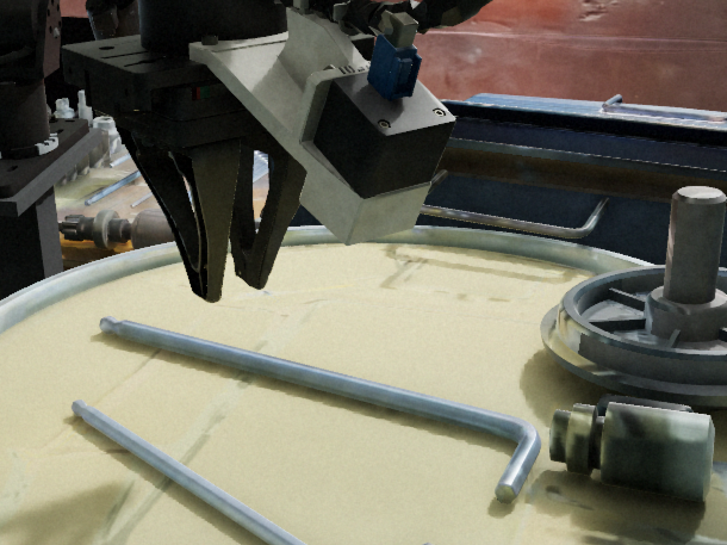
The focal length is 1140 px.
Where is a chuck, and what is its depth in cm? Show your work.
Location: (654, 440)
Opposite edges: (549, 438), (712, 459)
Span in the image = √((712 - 549)² + (459 - 438)²) = 164 px
Actual span ≈ 5.8 cm
Depth = focal length × actual span / span in the image = 1140 × 5.8 / 164 = 40.3 cm
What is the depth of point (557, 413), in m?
0.439
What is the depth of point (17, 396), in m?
0.517
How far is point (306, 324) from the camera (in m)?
0.576
